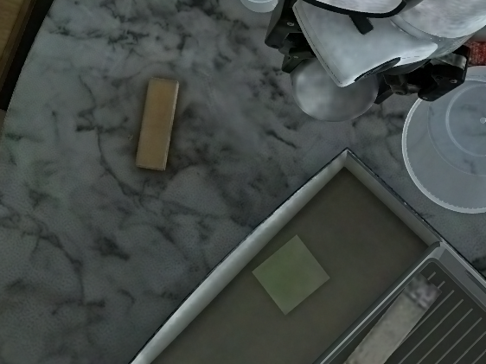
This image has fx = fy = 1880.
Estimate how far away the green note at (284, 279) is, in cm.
158.8
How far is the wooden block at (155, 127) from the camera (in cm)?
158.8
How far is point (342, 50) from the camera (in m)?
1.200
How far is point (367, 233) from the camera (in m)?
1.568
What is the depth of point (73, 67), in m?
1.610
